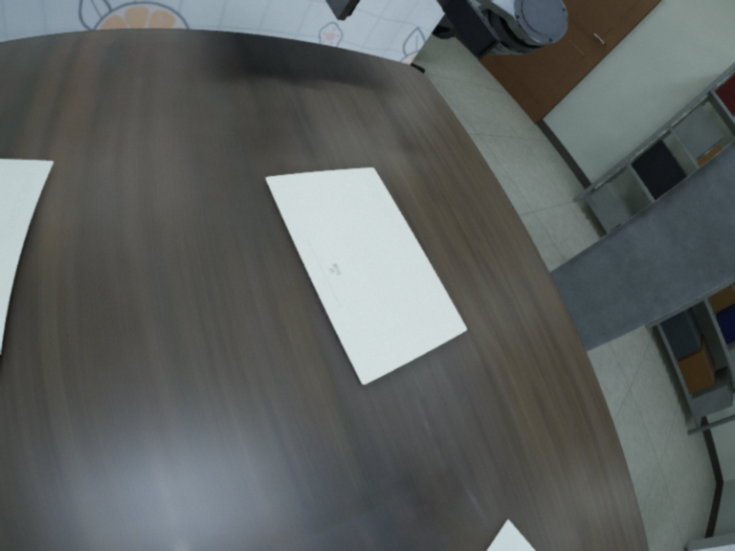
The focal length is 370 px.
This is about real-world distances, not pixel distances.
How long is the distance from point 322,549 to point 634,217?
53.2cm

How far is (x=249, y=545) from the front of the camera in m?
0.128

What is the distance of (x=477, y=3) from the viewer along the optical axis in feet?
1.175

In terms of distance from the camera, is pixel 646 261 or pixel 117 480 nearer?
pixel 117 480

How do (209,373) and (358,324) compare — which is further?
(358,324)

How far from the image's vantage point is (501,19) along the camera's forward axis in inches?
13.43

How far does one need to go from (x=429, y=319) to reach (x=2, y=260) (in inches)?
10.11

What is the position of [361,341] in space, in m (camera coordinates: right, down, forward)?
(-0.003, 0.037, 0.204)

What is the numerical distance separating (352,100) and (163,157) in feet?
0.622

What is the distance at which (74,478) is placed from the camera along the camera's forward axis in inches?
4.15

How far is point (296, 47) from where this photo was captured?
1.080 feet

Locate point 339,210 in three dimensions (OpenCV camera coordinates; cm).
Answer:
(-1.9, -4.3, 24.2)

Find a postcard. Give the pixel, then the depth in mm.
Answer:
[404,319], 224 mm

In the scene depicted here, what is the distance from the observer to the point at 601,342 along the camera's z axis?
49.8cm

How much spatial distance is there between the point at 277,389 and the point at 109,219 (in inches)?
5.17

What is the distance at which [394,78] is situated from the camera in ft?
1.261

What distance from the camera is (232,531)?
0.421 ft

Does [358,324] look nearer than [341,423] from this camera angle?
No
